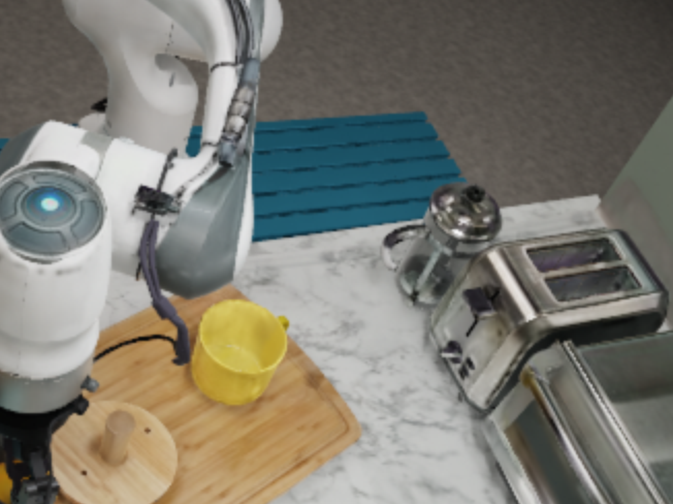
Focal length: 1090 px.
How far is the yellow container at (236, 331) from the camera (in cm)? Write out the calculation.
Physical size ≈ 13.0 cm
Edges: (212, 400), (257, 303)
Size in pixels = √((257 − 212)² + (400 − 303)²) = 107 px
Depth = focal length × physical size ÷ size in pixels = 1090 × 13.0 ÷ 107 = 132.4 cm
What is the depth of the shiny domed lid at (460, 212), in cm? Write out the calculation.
Physical size ≈ 9.3 cm
Edges: (429, 212), (499, 212)
Size in pixels = 499 − 429 = 70 px
Depth = focal length × physical size ÷ size in pixels = 1090 × 9.3 ÷ 70 = 144.8 cm
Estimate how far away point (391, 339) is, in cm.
149.7
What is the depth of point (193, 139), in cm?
172.7
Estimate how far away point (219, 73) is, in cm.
79.7
